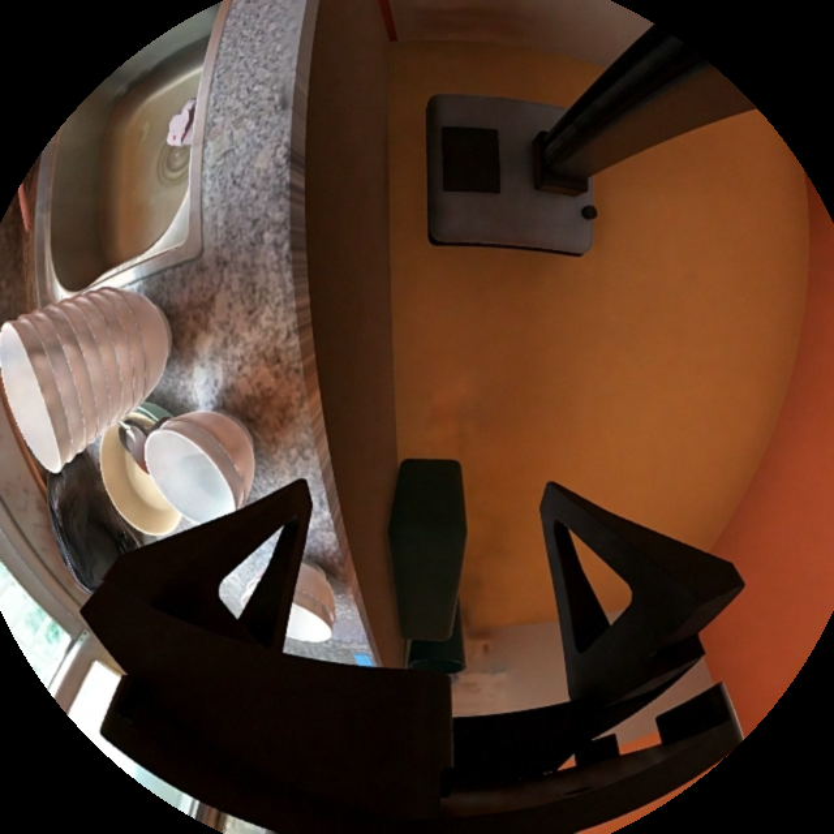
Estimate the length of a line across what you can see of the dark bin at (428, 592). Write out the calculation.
Actual size ~ 23.7 cm
Opposite edges: (389, 549), (465, 549)
Size in the image = 465 - 389 = 76 px
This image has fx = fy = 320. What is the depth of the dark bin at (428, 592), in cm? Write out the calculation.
Distance = focal length * actual size / size in the image = 320 * 23.7 / 76 = 99.8 cm
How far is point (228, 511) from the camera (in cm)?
24.7
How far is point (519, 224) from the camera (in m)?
0.698
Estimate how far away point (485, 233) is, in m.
0.723
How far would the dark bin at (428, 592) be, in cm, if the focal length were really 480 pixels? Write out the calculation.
Distance = focal length * actual size / size in the image = 480 * 23.7 / 76 = 149.7 cm
